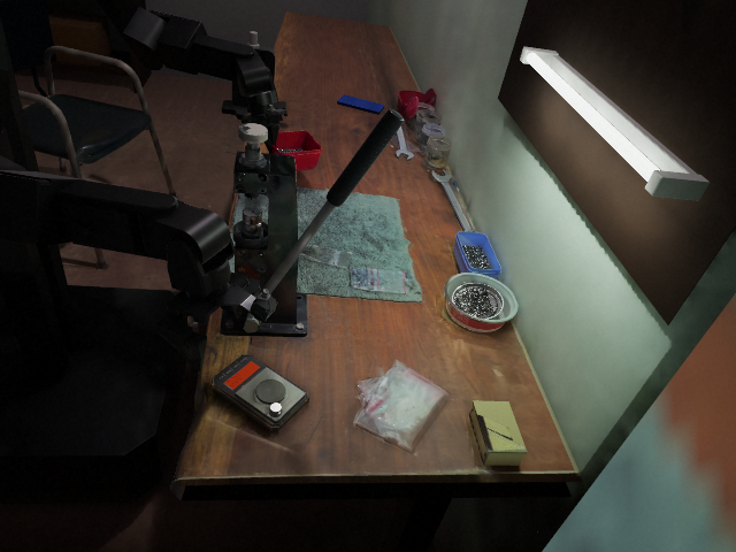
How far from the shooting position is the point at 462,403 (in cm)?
90.3

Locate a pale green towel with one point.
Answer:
(368,214)

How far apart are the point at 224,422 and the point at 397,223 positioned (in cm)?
66.0

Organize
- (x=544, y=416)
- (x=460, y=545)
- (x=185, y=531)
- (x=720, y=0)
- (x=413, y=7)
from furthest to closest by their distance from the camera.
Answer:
(x=413, y=7) > (x=185, y=531) > (x=460, y=545) > (x=544, y=416) > (x=720, y=0)

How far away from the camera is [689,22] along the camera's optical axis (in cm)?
65.0

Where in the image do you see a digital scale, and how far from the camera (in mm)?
(255, 399), 818 mm

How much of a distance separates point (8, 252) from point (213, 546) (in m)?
0.859

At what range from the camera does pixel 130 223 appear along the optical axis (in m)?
0.696

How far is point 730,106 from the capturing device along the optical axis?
582 millimetres

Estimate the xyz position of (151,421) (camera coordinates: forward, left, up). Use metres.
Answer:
(1.371, 0.545, -0.366)

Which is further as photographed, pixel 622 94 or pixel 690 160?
pixel 622 94

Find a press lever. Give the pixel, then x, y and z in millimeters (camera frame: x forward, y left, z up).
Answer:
(368,156), at (737, -1, 161)

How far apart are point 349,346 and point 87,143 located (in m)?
1.550

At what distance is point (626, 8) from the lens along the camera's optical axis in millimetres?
773

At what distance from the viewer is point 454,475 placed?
0.793 m

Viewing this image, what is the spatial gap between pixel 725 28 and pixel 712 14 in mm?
31

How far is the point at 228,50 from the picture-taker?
126.1 cm

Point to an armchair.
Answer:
(70, 123)

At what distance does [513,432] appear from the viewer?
82.5 centimetres

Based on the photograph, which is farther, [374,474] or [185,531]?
[185,531]

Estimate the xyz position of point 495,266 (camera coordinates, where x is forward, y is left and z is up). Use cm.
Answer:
(117.3, -27.3, 2.1)
